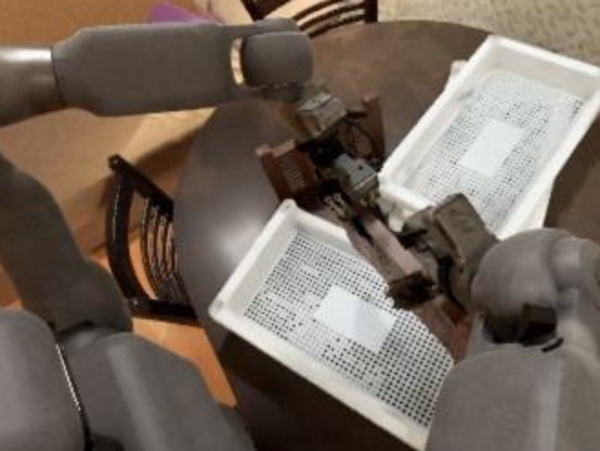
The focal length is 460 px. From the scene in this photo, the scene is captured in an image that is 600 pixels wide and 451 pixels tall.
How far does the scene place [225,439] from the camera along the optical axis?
0.639 meters

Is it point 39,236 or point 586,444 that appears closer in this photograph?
point 586,444

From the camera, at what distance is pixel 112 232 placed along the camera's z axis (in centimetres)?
108.5

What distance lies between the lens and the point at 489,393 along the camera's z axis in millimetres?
283

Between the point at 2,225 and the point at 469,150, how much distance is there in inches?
35.54

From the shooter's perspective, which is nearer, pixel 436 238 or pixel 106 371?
pixel 436 238

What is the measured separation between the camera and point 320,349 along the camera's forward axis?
92.8cm

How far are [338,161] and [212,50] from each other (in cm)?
20.7

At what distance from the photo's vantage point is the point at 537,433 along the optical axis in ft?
0.801

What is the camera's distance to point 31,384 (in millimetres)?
313

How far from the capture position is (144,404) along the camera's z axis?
0.533 m

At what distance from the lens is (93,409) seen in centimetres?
53.6

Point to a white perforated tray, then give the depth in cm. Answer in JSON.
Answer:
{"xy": [376, 324], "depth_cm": 92.5}

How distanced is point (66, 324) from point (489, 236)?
1.710ft

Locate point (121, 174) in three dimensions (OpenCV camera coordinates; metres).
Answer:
(-0.440, -0.128, 1.146)

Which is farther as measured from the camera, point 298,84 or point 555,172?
point 555,172

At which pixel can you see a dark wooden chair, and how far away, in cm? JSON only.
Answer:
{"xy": [168, 304], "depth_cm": 102.1}

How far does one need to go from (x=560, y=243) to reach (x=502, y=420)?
0.137 metres

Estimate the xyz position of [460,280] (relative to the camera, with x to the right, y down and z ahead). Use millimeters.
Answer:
(147, 49, 416)
